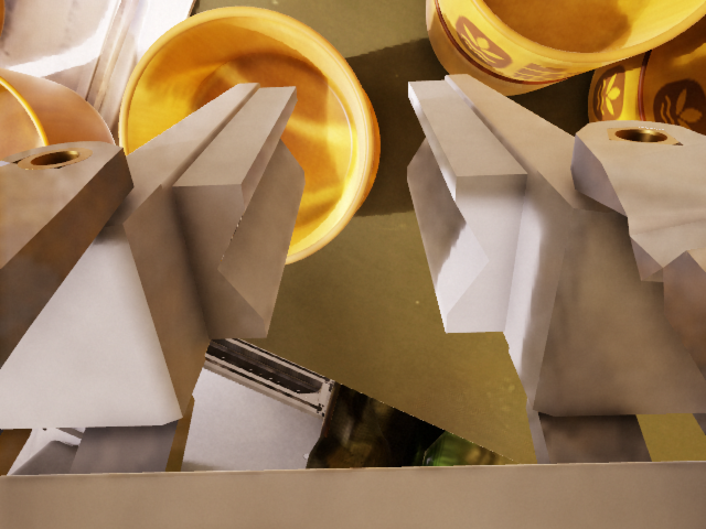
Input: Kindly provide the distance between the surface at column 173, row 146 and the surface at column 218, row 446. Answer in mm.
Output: The distance separating the surface at column 173, row 146 and the surface at column 218, row 446 is roughly 691 millimeters.
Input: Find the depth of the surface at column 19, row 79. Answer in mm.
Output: The distance between the lens and the surface at column 19, row 79 is 217 millimeters.
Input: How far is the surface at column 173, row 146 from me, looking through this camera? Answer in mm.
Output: The image puts the surface at column 173, row 146 at a depth of 63 millimeters.
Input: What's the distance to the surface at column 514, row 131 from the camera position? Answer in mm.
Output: The surface at column 514, row 131 is at a depth of 62 millimeters.
